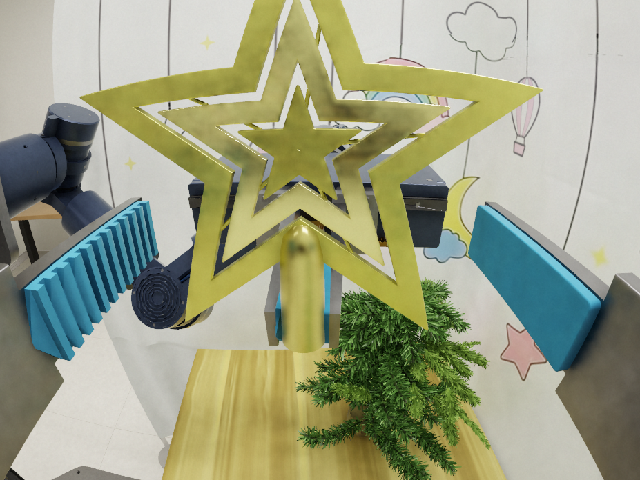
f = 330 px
As far as I can tell, the gold star ornament at [304, 288] is 4 in from the camera.
Looking through the camera, the surface at [36, 192] is about 12 in away.
Looking through the camera, the surface at [270, 36] is about 3 in away.
The image puts the surface at [106, 458] at a depth of 38 in.
The estimated depth of the surface at [309, 89] from the camera is 3 in.
